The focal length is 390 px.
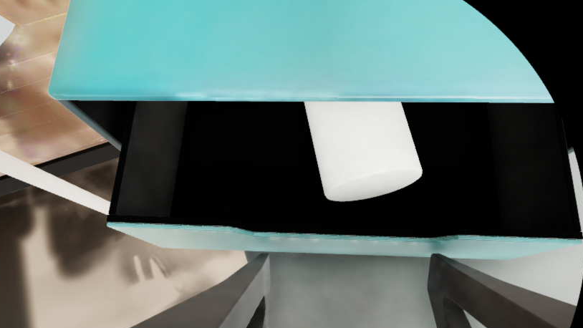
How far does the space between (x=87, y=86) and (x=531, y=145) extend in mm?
132

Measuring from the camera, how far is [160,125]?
136 mm

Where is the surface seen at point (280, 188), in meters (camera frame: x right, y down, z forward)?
(-0.004, 0.010, 0.150)

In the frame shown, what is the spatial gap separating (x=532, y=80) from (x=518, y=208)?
0.186ft

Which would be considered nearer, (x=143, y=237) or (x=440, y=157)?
(x=143, y=237)

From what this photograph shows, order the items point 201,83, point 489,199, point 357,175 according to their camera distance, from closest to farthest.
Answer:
1. point 201,83
2. point 357,175
3. point 489,199

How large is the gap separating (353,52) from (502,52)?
0.121 feet

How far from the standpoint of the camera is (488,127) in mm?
154

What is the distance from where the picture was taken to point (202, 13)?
0.329ft

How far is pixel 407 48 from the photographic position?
94mm

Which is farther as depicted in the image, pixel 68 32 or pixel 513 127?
pixel 513 127

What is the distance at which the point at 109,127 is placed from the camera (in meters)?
0.12

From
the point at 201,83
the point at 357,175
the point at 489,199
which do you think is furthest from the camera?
the point at 489,199

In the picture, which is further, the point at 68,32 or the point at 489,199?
the point at 489,199

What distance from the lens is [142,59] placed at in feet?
0.32

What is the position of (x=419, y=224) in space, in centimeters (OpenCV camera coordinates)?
(4.8, 2.3, 14.3)

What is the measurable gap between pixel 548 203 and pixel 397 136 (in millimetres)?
49

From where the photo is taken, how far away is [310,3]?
100 mm

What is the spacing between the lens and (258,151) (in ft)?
0.51

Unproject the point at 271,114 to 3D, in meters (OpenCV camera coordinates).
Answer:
(-0.008, -0.020, 0.161)

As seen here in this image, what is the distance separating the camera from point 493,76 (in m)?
0.09

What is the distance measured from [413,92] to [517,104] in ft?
0.22

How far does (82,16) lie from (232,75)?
0.04m
